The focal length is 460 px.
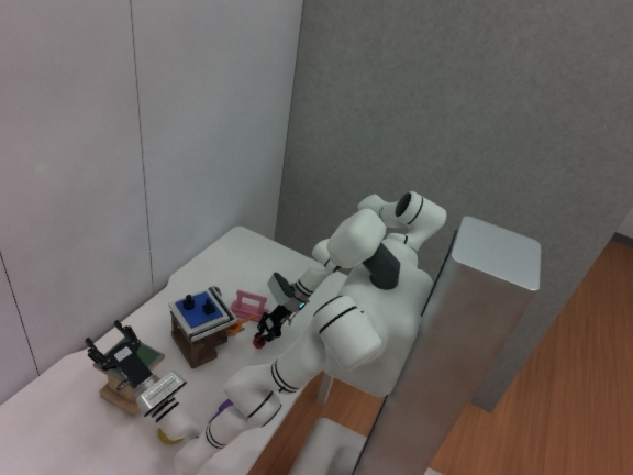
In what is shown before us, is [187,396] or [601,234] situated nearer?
[187,396]

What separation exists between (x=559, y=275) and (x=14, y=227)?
68.33 inches

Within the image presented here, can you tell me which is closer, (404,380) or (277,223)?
(404,380)

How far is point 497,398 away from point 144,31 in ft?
6.820

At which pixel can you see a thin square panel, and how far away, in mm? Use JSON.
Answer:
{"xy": [201, 318], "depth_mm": 1279}

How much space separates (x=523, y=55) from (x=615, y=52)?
25.4 cm

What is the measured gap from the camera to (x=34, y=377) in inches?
48.59

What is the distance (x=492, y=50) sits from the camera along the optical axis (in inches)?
57.52

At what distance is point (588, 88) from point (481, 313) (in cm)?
98.5

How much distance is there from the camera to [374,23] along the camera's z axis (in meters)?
1.601

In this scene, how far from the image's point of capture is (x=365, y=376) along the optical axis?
101.2 cm

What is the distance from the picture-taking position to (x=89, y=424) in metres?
1.152

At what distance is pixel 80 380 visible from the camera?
1.240 m

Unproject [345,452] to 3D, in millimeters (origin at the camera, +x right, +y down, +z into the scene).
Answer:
(103, 750, 1595)

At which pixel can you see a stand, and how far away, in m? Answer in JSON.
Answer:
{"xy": [192, 348], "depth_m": 1.248}

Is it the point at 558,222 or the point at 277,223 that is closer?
the point at 558,222

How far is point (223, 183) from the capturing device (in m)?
1.662

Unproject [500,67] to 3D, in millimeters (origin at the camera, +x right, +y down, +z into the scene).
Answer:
(604, -556, 1475)

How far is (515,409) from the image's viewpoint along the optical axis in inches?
89.13
